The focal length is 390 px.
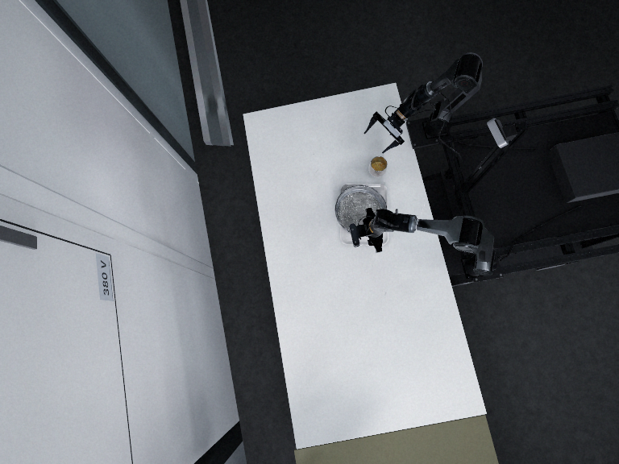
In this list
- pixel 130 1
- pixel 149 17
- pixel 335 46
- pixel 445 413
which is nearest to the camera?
pixel 445 413

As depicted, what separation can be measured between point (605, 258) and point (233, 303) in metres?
2.144

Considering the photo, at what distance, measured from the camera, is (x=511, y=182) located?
5.335ft

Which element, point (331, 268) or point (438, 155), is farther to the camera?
point (438, 155)

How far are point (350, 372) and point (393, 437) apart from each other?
0.870 ft

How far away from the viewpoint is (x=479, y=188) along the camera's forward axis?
1629mm

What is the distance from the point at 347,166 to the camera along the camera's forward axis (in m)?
1.671

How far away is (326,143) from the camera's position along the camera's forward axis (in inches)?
67.03

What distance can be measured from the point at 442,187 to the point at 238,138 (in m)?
1.312

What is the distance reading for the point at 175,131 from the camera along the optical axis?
7.483 feet

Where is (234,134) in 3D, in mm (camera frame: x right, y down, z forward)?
(-488, -642, 2581)

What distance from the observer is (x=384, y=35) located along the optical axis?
2679 mm

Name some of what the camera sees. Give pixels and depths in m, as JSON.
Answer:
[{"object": "silver sieve", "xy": [373, 193], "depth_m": 1.618}]

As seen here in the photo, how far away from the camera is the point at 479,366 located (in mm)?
2143

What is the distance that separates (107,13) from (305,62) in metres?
1.301

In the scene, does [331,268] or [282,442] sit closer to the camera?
[331,268]

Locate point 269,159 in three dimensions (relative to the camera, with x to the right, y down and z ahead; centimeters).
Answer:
(-17.2, -31.2, 170.3)

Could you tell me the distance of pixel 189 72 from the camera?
271.9cm
